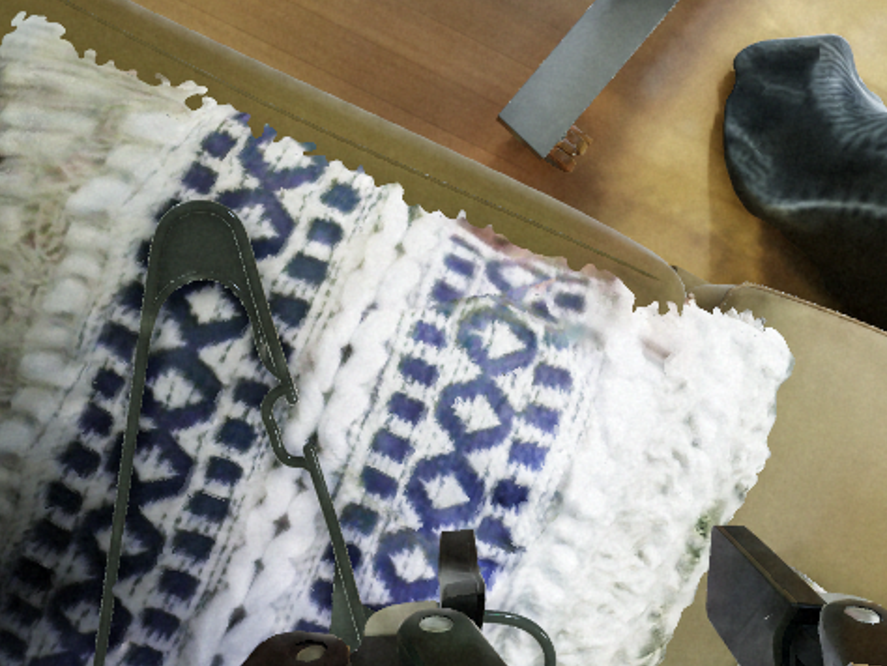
[INFO] the patterned woven furnishing at [416, 433] left-right relation to gripper: Left.
[INFO] sideways and up-down end effector shift to the dark clothes hanger at [189, 232]: 14.9 centimetres left, 7.4 centimetres up.
[INFO] required lateral move for pixel [294, 434]: Left.
[INFO] the dark clothes hanger at [189, 232] distance along gripper axis: 22.2 centimetres.
[INFO] range to the patterned woven furnishing at [416, 433]: 39.0 centimetres.
[INFO] pixel [294, 434] depth along approach from the jaw tips: 22.5 centimetres.
[INFO] pixel [216, 434] side relative to gripper (left/right): Left.
[INFO] pixel [216, 434] camera distance: 38.5 centimetres.
